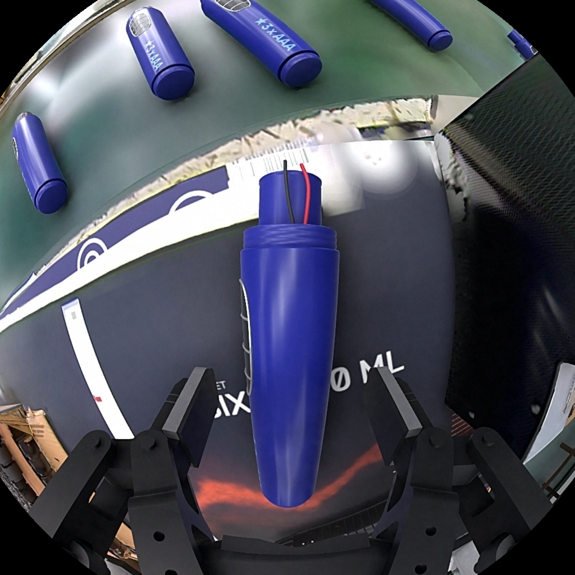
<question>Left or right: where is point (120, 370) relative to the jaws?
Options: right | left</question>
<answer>left</answer>
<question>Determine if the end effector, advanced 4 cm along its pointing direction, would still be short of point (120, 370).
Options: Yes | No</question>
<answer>No</answer>
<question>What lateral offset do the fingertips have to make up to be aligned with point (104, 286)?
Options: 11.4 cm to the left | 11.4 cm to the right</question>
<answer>11.4 cm to the left</answer>
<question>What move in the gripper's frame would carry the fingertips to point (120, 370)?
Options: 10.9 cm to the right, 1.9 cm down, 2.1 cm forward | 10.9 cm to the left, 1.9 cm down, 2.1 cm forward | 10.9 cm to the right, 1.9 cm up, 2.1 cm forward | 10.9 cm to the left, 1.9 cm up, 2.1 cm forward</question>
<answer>10.9 cm to the left, 1.9 cm down, 2.1 cm forward</answer>
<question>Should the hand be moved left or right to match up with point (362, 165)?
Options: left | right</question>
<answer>right</answer>
